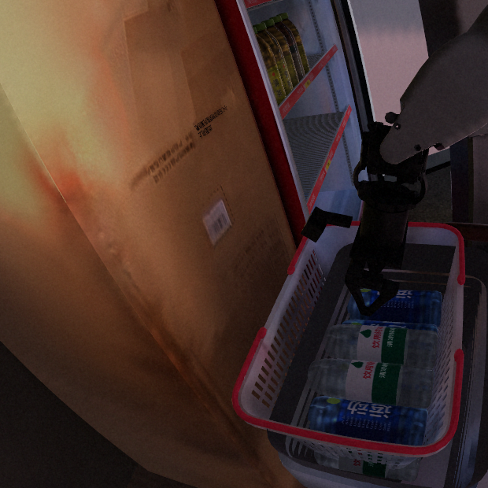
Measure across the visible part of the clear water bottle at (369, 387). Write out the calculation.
Physical size ≈ 6.1 cm
Endpoints: (368, 402), (372, 361)
Apparent size = sqrt((372 - 368)^2 + (402 - 361)^2) = 41 px
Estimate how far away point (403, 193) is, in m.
0.448
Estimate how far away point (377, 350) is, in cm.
59.6
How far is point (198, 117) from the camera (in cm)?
54.4
